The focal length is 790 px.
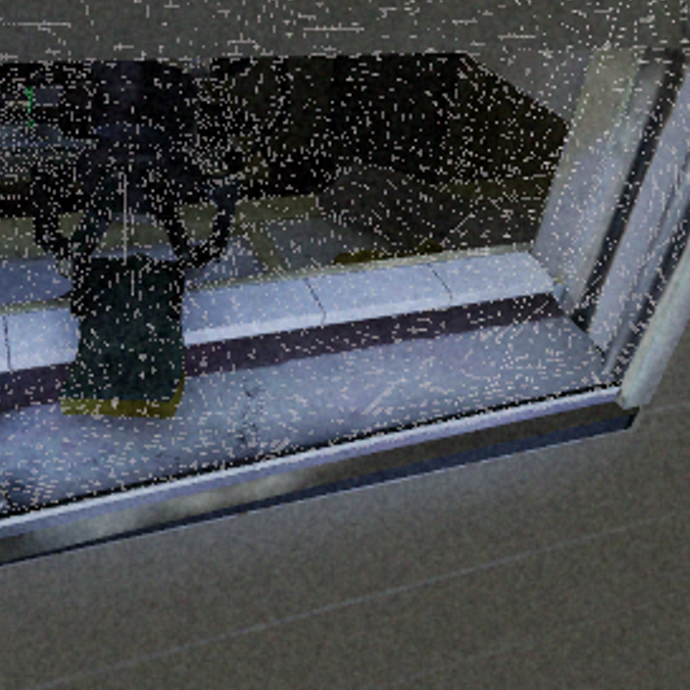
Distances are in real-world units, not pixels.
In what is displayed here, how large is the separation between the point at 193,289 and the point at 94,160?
0.121 metres

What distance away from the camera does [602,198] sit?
613 millimetres

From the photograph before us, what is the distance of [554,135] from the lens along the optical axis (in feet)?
7.309

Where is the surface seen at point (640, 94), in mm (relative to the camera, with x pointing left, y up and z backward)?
(-210, 179, -561)

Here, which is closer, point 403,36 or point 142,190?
point 403,36

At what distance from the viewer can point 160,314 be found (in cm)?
51.8

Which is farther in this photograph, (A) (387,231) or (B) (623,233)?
(A) (387,231)

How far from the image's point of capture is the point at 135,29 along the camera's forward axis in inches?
14.53

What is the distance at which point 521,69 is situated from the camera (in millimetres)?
806

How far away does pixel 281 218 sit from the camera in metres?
1.222

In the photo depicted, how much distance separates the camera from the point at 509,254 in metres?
0.690

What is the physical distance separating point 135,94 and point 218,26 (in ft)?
0.430

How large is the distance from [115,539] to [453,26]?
36.7cm

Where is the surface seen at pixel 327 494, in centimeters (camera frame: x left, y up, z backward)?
(1.3, -10.0, -55.0)

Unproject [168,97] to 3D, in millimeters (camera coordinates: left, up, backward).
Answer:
(117, 164, -502)

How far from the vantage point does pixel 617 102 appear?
0.574 m

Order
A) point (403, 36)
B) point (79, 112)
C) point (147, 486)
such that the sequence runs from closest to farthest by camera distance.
point (403, 36)
point (147, 486)
point (79, 112)

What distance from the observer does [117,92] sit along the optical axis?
49.6 cm

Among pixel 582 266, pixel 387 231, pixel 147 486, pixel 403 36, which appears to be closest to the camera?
pixel 403 36

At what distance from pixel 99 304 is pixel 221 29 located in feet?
0.694

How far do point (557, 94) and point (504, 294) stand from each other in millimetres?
242

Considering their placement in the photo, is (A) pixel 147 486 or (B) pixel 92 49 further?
(A) pixel 147 486

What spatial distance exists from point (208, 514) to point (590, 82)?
42.0cm
